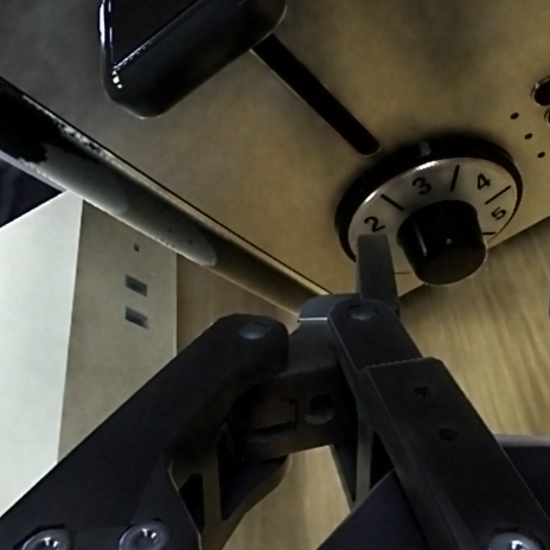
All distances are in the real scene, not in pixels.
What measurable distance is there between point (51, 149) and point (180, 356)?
0.065 metres

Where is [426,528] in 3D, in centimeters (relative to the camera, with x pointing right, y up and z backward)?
(1.7, -2.7, -8.2)

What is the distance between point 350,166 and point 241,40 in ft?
0.246

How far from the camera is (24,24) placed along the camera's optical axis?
12.8cm

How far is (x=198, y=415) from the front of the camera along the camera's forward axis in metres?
0.103

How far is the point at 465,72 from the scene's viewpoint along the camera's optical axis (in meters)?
0.152

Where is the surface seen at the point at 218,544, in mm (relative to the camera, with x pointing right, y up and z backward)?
(-8, -39, -115)

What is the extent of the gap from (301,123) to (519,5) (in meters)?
0.053

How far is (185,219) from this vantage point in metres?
0.179

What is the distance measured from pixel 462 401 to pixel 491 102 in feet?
0.297

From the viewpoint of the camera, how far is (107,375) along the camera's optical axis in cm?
26.0

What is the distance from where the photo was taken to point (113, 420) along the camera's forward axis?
0.102 m

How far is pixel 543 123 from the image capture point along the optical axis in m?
0.170

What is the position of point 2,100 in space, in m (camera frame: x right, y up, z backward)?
(-0.053, 0.035, -0.142)

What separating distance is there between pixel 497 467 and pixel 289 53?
0.090 m

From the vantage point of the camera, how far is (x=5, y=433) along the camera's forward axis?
0.250 metres

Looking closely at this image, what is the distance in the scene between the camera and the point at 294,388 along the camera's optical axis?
0.122 m

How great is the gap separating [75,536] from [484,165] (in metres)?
0.125
